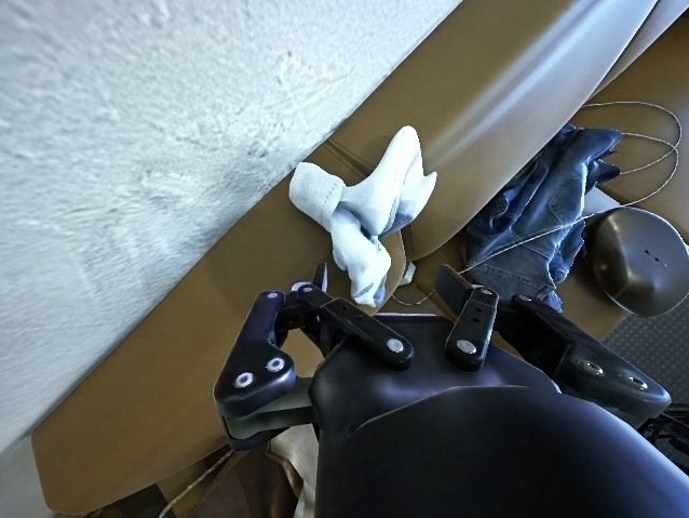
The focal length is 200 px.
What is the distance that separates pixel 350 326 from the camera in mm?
79

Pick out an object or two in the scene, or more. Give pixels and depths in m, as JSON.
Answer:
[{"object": "dark glossy oval shell", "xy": [642, 267], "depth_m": 0.466}]

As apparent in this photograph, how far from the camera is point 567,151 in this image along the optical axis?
1.520ft

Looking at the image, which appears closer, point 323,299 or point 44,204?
point 323,299

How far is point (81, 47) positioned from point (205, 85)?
5.5cm

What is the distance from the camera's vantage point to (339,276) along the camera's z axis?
0.260 metres

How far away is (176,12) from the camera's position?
0.107m

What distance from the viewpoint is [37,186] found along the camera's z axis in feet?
0.385

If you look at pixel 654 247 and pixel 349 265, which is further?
pixel 654 247

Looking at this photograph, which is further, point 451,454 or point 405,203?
point 405,203

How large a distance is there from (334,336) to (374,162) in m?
0.218

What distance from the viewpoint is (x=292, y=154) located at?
0.243 meters

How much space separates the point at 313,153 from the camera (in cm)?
26.5

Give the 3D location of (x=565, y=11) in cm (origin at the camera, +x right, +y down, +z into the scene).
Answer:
(26.0, -29.1, 23.7)

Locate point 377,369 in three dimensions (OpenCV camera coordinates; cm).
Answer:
(1.1, 3.7, 6.8)

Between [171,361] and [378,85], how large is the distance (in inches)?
17.15

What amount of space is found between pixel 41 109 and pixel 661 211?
1113 millimetres

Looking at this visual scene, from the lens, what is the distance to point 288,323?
0.108 meters
